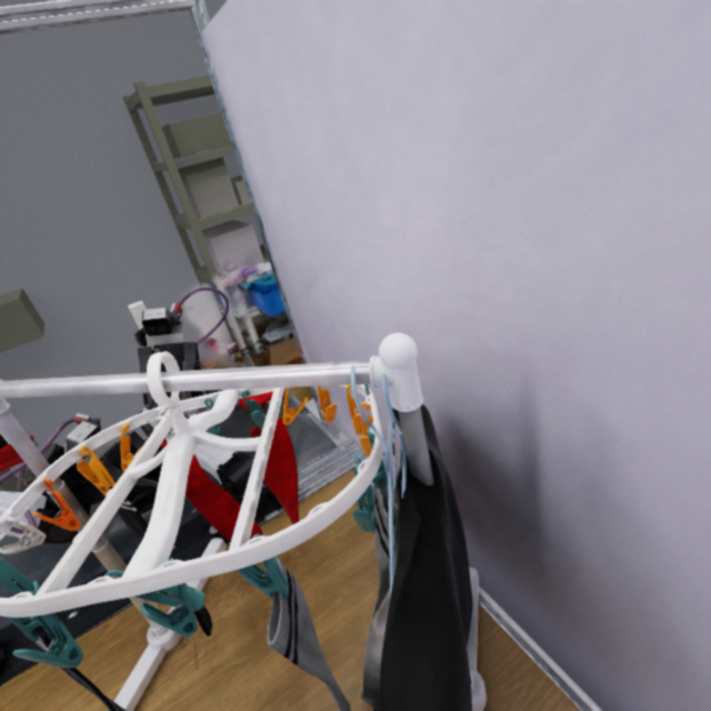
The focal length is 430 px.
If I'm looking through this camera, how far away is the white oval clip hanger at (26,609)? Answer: 33.0 cm.
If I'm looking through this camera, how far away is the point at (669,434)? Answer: 34.8 cm.
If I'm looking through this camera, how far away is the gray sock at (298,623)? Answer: 38.2 cm.
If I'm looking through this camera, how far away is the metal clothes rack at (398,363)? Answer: 33.7 cm.
